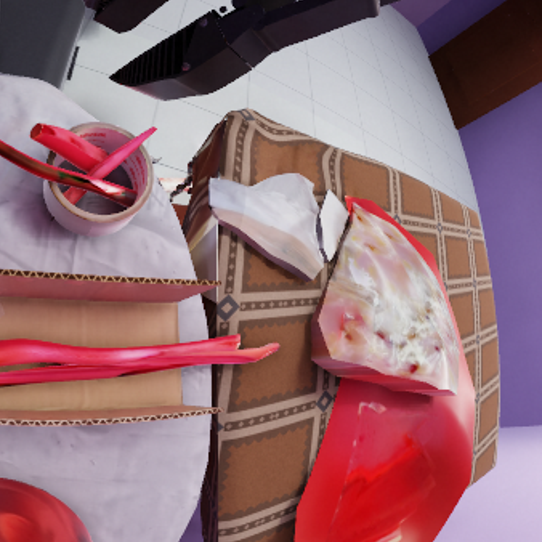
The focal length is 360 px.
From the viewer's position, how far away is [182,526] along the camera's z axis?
0.256 meters

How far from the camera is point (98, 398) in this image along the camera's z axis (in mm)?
238

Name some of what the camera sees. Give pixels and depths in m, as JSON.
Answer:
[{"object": "large red sheet", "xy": [368, 451], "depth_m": 0.381}, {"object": "plastic bag", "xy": [376, 276], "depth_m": 0.422}, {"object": "red tube", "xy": [93, 154], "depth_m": 0.244}]

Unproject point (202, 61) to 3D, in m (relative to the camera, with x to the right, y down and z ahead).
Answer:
(-0.025, -0.085, 0.129)

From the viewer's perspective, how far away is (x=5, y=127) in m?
0.230

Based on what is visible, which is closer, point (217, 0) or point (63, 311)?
point (63, 311)

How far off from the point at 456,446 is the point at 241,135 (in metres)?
0.479

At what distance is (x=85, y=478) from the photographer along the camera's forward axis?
0.220 m

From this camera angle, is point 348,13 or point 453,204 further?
point 453,204

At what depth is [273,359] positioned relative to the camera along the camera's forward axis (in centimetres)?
35.0

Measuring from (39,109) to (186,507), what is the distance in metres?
0.377

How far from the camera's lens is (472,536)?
1.639 ft

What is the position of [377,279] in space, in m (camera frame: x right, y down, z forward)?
(0.128, 0.012, 0.422)

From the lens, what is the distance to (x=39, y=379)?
0.204m

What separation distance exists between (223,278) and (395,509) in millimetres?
316

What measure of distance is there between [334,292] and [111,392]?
25.5cm

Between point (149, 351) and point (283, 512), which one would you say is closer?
point (149, 351)

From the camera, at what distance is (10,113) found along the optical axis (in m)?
0.234
